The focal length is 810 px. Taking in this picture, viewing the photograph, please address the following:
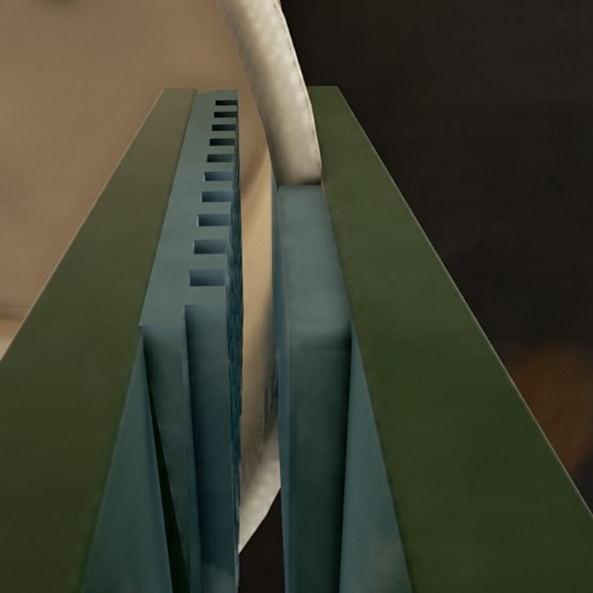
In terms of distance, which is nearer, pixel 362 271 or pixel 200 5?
pixel 362 271

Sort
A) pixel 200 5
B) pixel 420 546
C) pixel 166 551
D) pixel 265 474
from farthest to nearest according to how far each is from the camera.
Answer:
pixel 200 5
pixel 265 474
pixel 166 551
pixel 420 546

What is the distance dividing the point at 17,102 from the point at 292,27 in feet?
0.181

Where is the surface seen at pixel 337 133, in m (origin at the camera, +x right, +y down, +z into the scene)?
(0.003, -0.013, 0.065)

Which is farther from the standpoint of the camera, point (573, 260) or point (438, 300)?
point (573, 260)

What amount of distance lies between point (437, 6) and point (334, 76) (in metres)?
0.023

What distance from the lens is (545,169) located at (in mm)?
169

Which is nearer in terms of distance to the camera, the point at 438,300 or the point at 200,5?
the point at 438,300

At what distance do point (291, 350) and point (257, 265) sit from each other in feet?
0.218

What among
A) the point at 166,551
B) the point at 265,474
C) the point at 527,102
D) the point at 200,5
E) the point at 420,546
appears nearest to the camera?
the point at 420,546

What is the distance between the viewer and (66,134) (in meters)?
0.135

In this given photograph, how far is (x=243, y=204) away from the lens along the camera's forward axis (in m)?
0.137

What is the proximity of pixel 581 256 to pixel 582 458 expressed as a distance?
0.056m

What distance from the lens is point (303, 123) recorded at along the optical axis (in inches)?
2.16

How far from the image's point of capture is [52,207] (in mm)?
141

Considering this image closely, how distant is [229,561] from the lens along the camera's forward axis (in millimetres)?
48

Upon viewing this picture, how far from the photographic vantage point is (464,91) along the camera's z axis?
16.2cm

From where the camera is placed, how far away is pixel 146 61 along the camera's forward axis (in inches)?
5.09

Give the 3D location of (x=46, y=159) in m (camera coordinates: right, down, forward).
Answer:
(-0.042, -0.023, 0.137)

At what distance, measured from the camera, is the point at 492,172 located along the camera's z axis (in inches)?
6.68

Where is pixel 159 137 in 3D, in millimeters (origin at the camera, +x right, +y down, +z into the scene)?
(-11, -13, 65)

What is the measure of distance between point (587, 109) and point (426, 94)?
0.103 ft

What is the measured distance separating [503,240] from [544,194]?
13mm
